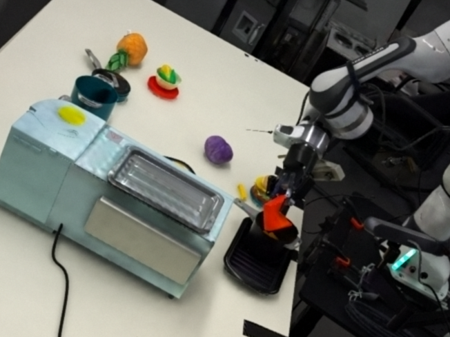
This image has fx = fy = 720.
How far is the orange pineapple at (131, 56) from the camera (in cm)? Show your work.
Actual size: about 7.8 cm
Opposite edges: (116, 48), (140, 61)
Size in pixels = sqrt((140 - 116)^2 + (61 - 48)^2) = 27 px
Depth = focal length * actual size / size in pixels = 720 * 7.8 / 27 = 208.0 cm
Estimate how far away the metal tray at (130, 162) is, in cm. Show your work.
Actual size: about 23.0 cm
Opposite edges: (117, 161), (217, 216)
Size in pixels = sqrt((217 - 117)^2 + (216 - 161)^2) = 114 px
Depth = focal length * actual size / size in pixels = 720 * 23.0 / 114 = 145.3 cm
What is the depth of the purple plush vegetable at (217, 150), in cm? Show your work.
Actual size: about 7.9 cm
Opposite edges: (213, 135), (222, 163)
Size in pixels = sqrt((222 - 213)^2 + (163 - 135)^2) = 29 px
Depth = focal length * actual size / size in pixels = 720 * 7.9 / 29 = 196.1 cm
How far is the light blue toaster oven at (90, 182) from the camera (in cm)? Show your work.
Actual size: about 44.8 cm
Opposite edges: (7, 136), (211, 249)
Size in pixels = sqrt((211 - 7)^2 + (249 - 136)^2) = 233 px
Depth = focal length * actual size / size in pixels = 720 * 44.8 / 233 = 138.4 cm
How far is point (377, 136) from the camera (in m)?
3.543
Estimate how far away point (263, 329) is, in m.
1.635
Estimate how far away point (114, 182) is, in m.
1.397
